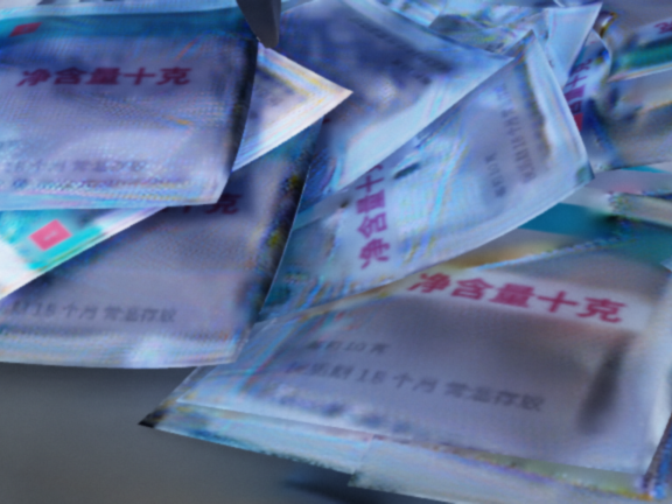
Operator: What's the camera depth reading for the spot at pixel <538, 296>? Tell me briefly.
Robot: I'd say 25.7 cm.
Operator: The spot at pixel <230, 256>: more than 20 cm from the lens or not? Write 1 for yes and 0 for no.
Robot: 1
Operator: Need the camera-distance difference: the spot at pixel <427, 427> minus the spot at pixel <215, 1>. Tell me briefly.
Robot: That's about -11.4 cm.
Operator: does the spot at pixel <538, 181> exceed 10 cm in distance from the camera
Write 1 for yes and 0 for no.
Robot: 1
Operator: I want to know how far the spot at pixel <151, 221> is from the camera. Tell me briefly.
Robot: I'd estimate 28.5 cm.
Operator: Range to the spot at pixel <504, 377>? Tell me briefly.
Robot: Maybe 23.9 cm.
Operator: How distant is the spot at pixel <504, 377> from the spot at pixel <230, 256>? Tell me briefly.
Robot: ~7.2 cm
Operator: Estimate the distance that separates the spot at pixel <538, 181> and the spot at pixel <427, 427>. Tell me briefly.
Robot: I get 7.2 cm.
